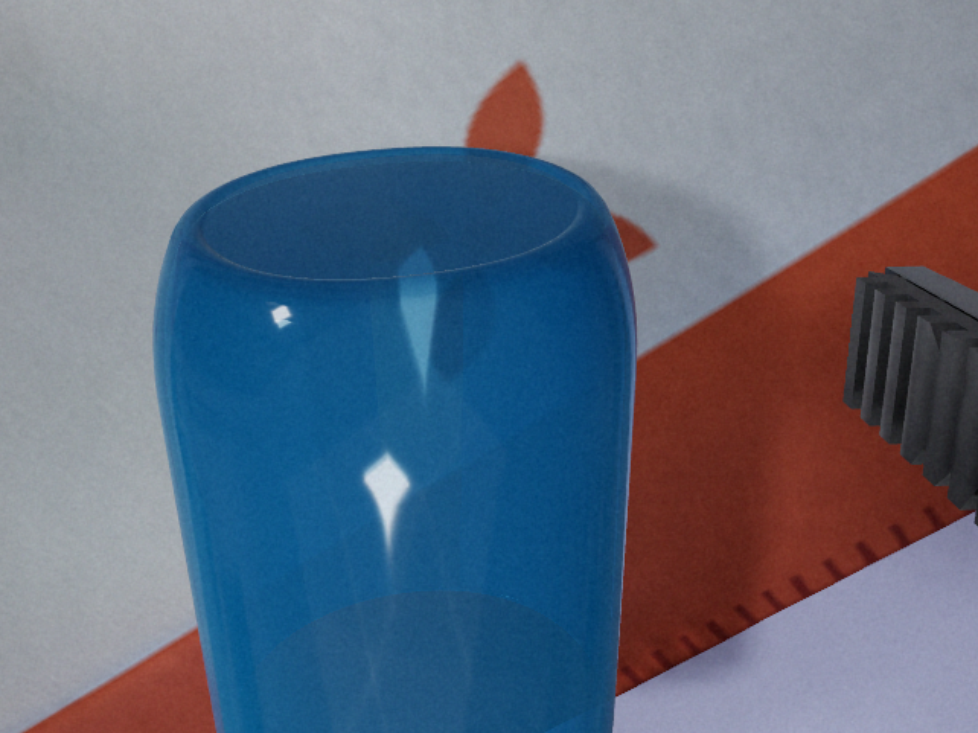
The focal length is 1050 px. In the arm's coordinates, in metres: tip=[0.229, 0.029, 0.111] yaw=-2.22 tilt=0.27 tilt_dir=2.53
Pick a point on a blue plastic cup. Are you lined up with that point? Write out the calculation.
Blue plastic cup: pixel (354, 636)
Spot straight below the gripper: (404, 68)
Offset right in the image ~ -0.009 m
Offset up in the image ~ -0.059 m
Image right, in the arm's axes = (cos(yaw), sin(yaw)) = (cos(-2.22), sin(-2.22)) = (-0.605, -0.797)
Image up, in the arm's axes = (-sin(yaw), cos(yaw)) = (0.797, -0.605)
Move = offset right * image right + offset up * image up = -0.009 * (-0.605, -0.797) + (-0.059) * (0.797, -0.605) = (-0.042, 0.043) m
Target = tip + move = (0.229, 0.029) + (-0.042, 0.043) = (0.187, 0.072) m
Distance to move = sqrt((-0.042)**2 + 0.043**2) = 0.060 m
Lined up (within 0.02 m)? 0.060 >= 0.02, so no
